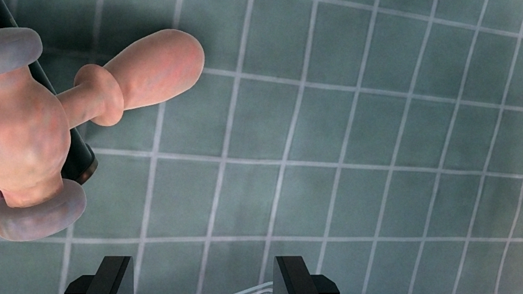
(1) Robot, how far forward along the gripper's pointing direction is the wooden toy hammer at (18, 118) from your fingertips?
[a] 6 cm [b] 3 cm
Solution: a
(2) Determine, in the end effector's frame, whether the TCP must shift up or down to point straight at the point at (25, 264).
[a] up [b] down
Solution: b
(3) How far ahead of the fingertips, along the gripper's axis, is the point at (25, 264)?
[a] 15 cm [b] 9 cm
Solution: a
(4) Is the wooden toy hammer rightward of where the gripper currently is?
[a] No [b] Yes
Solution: a
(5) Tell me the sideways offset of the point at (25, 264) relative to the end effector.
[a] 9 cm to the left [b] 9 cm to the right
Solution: a
